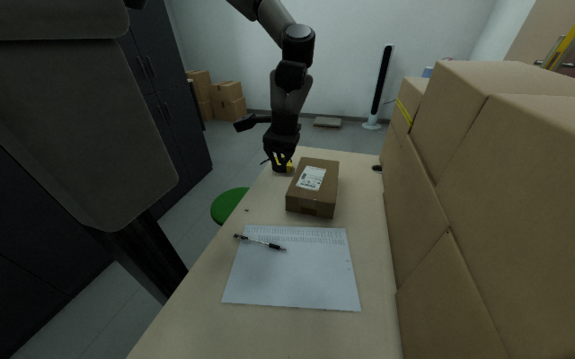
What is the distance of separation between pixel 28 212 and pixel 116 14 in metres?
1.205

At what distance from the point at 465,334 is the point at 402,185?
1.151 ft

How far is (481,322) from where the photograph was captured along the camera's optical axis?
20.2 cm

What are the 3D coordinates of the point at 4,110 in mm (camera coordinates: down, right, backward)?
(-74, -306, -208)

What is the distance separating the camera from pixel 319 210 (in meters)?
0.585

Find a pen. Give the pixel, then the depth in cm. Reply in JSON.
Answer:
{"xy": [260, 242], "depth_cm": 52.0}

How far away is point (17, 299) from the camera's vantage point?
891mm

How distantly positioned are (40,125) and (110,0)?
18.1cm

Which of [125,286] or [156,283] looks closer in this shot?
[156,283]

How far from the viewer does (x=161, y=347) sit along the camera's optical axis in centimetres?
35.6

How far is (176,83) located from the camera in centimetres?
152.7

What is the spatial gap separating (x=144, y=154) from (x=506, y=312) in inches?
20.68

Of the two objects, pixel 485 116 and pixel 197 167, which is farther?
pixel 197 167

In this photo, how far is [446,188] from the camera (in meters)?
0.309

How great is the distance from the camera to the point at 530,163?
18.0cm

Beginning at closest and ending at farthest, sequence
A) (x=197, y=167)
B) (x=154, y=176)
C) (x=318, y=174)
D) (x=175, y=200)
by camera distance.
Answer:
(x=154, y=176) → (x=318, y=174) → (x=175, y=200) → (x=197, y=167)

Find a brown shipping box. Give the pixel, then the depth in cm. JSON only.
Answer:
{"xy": [300, 198], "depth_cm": 57.9}

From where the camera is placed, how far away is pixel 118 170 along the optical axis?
316mm

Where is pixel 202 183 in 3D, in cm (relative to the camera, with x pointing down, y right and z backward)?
(4.2, -87.5, -197.5)
